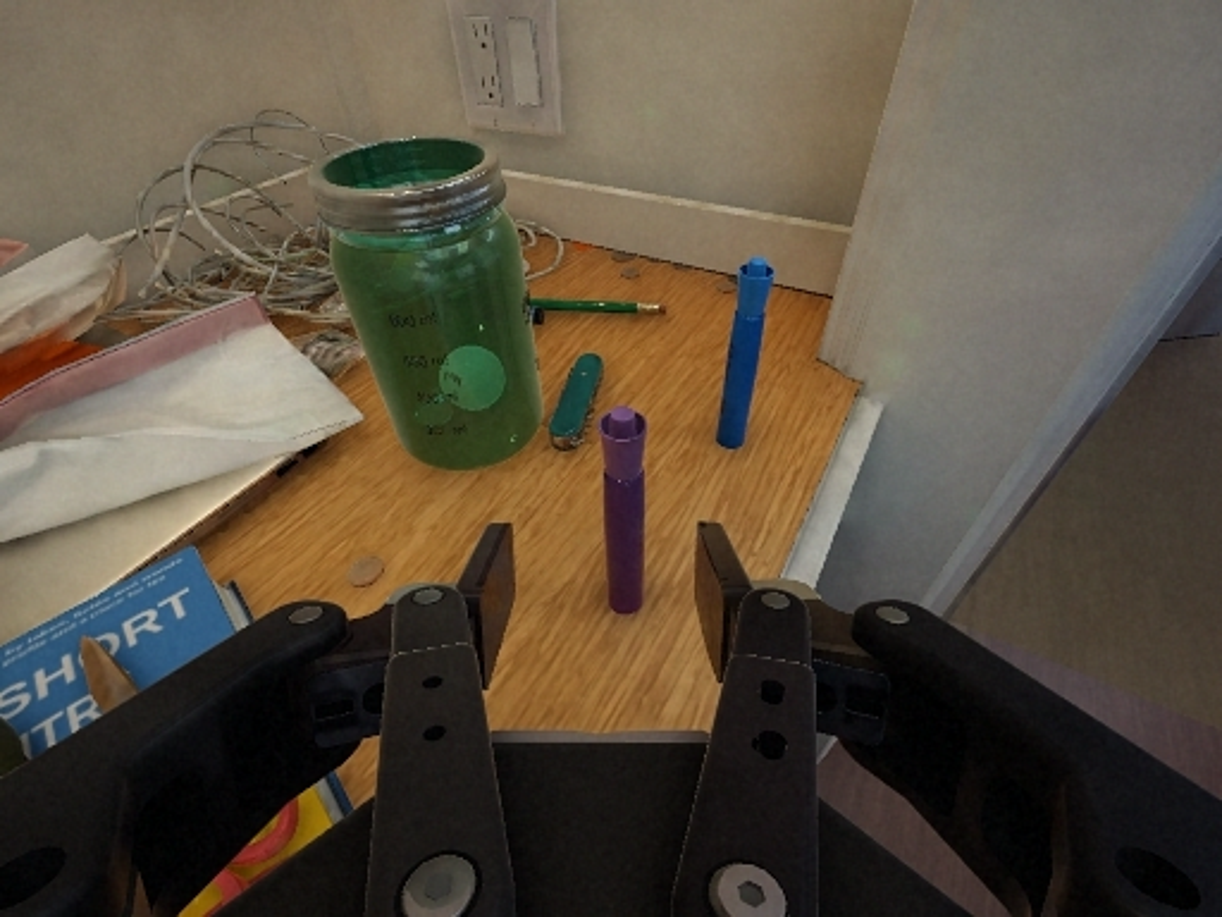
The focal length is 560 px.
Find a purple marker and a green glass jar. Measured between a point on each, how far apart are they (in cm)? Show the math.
Purple marker: pixel (628, 514), depth ≈ 22.3 cm
Green glass jar: pixel (471, 373), depth ≈ 29.2 cm
Gap across the image ≈ 10.3 cm
Depth gap = 29.2 − 22.3 = 6.9 cm
Total distance = √(gap across the image² + depth gap²) = √(10.3² + 6.9²) = 12.4 cm
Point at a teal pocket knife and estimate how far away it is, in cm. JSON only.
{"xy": [583, 383], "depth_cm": 38.6}
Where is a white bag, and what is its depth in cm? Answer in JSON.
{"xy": [130, 419], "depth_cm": 31.9}
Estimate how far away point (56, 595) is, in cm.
27.3
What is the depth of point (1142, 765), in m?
0.06
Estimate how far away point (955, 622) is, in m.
1.06
